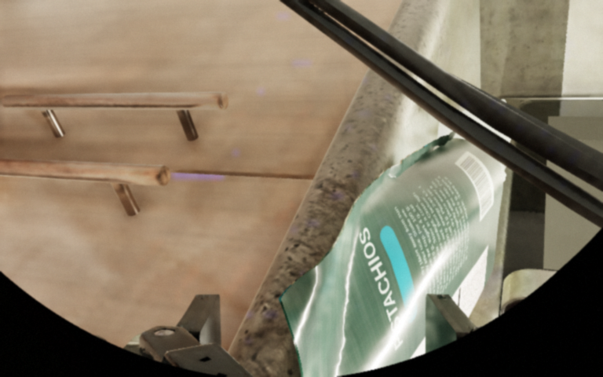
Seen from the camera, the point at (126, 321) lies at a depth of 28.3 centimetres.
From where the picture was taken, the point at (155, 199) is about 36.1 centimetres away.
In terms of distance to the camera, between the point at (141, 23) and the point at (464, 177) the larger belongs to the point at (141, 23).
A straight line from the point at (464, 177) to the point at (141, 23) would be 47.8 centimetres long.
